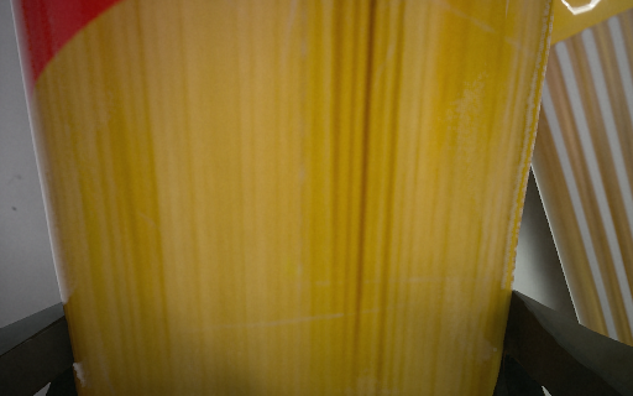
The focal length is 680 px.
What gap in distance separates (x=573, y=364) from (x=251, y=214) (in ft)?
0.161

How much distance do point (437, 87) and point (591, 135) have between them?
80 millimetres

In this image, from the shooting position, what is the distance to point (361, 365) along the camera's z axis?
4.44 inches

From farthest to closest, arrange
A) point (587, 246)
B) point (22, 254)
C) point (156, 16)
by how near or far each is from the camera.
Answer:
point (22, 254) > point (587, 246) > point (156, 16)

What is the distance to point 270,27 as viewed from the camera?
0.090 metres

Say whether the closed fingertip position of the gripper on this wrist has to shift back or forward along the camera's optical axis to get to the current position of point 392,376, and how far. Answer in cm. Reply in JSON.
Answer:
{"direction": "back", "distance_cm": 2.3}

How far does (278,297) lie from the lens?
0.106 m

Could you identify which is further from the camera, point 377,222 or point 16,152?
point 16,152

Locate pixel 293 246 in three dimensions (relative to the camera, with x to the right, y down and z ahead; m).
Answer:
(-0.003, 0.007, 0.103)

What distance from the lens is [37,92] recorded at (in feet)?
0.318

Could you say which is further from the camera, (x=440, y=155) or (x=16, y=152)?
(x=16, y=152)

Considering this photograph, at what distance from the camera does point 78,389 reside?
121 millimetres

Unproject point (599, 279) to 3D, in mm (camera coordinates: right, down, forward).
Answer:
(74, 21, 178)

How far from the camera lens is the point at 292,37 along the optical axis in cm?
9.1

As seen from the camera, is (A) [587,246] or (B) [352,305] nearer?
(B) [352,305]

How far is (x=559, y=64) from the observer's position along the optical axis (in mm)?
154

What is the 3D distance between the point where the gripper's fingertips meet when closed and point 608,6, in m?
0.096

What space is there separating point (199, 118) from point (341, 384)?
0.051m

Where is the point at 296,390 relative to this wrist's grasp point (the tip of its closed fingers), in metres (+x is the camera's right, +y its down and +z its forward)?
(0.000, 0.007, -0.025)

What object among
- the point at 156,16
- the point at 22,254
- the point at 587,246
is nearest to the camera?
the point at 156,16

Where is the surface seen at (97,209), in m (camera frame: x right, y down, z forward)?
(-0.032, 0.002, 0.101)

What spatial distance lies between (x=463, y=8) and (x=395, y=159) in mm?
23

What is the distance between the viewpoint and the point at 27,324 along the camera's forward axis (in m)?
0.109

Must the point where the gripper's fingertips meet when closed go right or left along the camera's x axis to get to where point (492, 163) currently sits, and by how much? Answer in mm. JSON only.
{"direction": "right", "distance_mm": 30}

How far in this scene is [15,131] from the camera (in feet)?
0.592

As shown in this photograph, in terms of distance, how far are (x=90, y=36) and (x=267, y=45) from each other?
24mm
